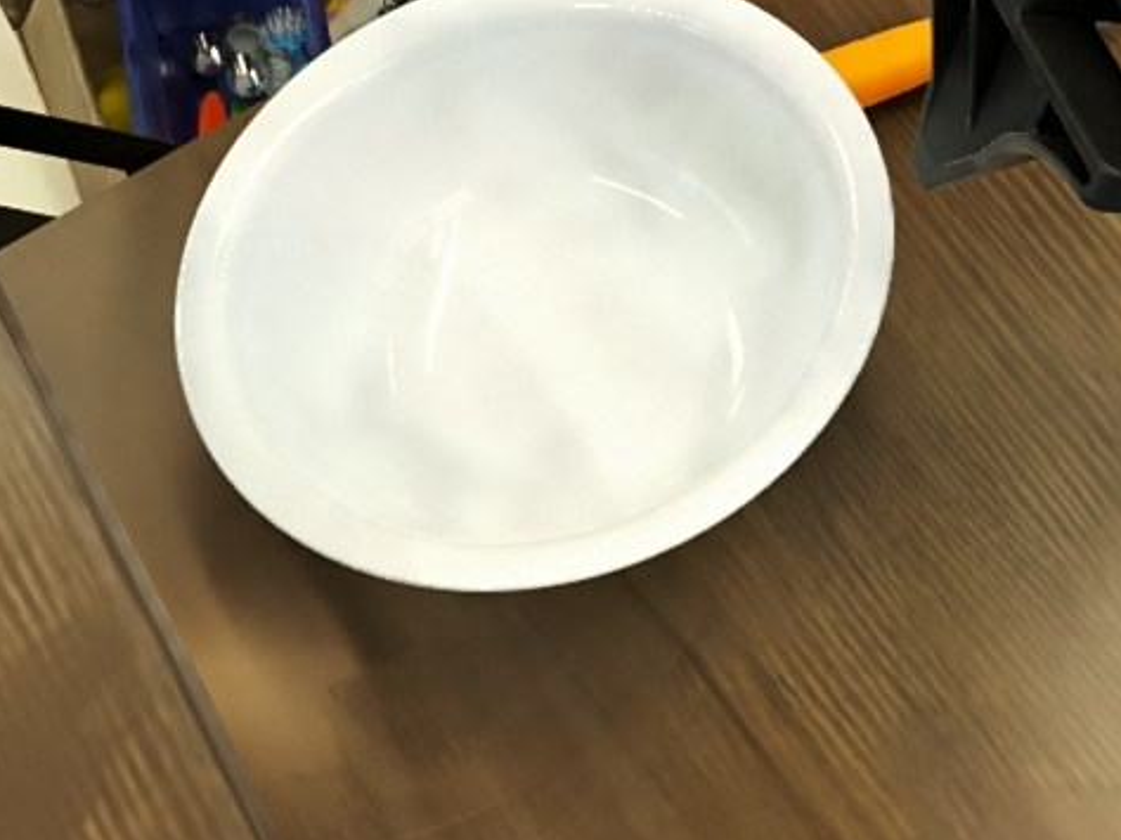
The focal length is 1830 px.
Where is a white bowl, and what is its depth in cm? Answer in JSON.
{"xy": [400, 360], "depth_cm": 58.3}
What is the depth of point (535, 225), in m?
0.60
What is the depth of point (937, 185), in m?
0.46
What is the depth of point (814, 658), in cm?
53.0
